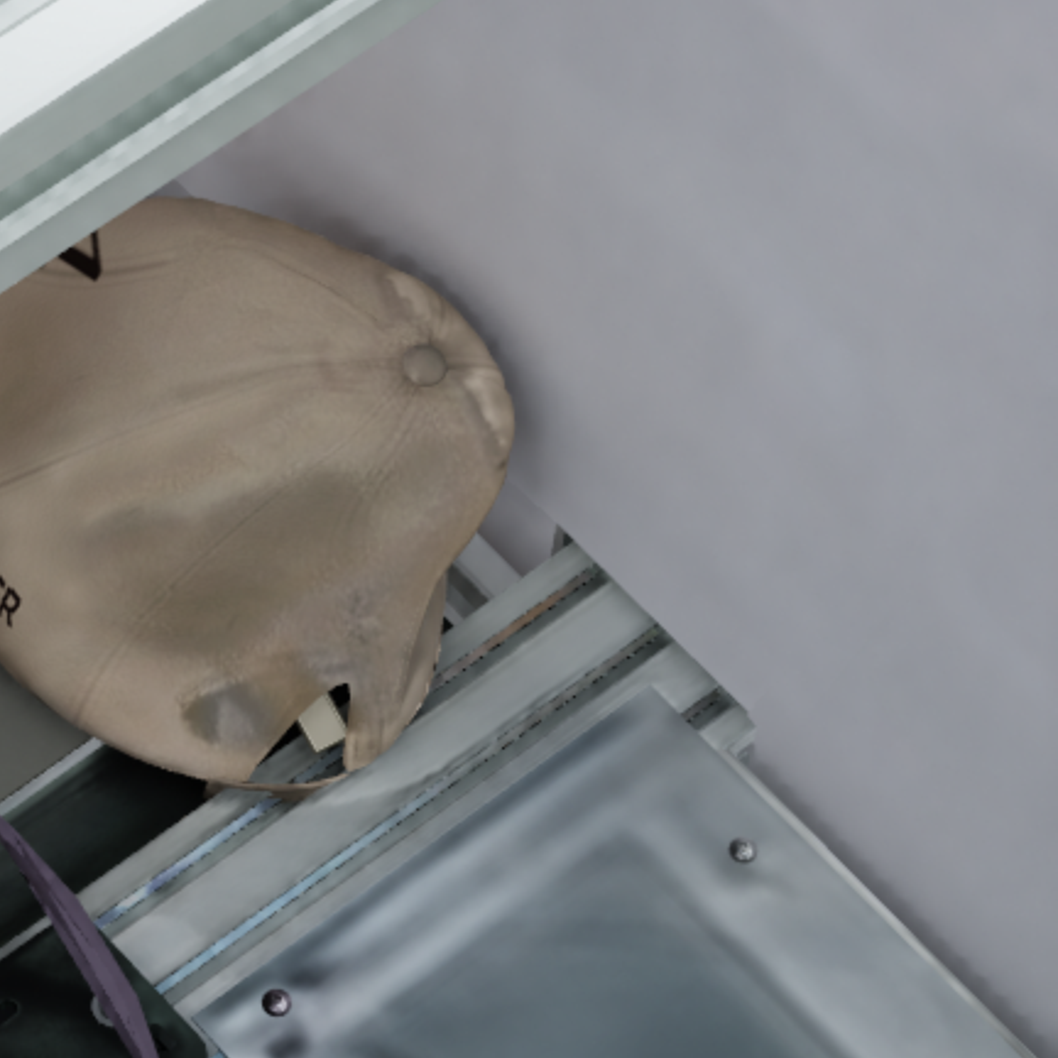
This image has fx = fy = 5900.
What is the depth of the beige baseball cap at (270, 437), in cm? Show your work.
Physical span ≈ 18.4 cm
Opposite edges: (2, 665), (439, 294)
Apparent span = √((439 - 2)² + (665 - 294)²) = 573 px
Depth = focal length × physical span / apparent span = 5900 × 18.4 / 573 = 189.5 cm
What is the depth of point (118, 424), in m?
1.882
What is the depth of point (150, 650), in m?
1.877
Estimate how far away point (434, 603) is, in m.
1.899
